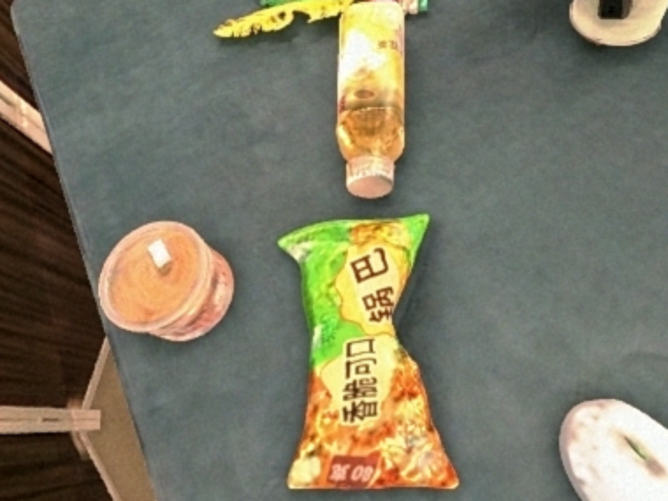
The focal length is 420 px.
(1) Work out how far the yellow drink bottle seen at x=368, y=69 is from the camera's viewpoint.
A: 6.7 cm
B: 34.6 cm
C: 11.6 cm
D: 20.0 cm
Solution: B
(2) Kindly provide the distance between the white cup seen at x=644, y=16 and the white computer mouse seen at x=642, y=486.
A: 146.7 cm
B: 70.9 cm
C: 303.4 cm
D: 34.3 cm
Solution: D
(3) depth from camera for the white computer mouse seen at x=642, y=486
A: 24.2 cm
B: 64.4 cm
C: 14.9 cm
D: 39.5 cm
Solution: A
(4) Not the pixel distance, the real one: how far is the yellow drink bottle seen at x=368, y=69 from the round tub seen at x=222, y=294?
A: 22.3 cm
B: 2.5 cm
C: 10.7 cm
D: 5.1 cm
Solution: A
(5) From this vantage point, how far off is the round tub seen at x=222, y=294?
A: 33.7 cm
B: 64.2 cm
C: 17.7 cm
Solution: A
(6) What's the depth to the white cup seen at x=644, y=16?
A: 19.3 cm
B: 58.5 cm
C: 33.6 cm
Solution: C
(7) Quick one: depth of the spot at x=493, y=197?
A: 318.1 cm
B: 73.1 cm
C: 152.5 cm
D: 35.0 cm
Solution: D
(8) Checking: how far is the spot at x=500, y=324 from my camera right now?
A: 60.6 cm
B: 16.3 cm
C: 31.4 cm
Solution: C
